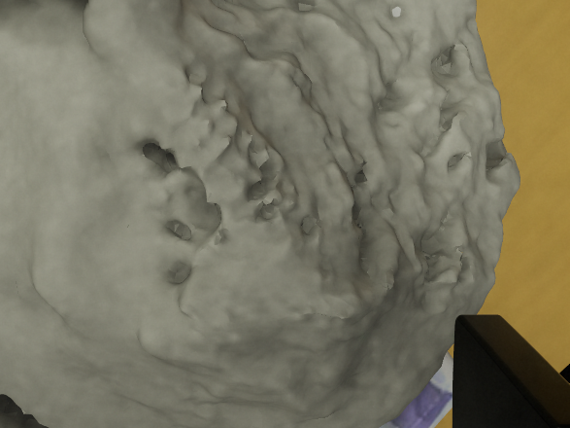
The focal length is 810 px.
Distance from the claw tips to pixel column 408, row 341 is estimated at 5.0 centimetres.
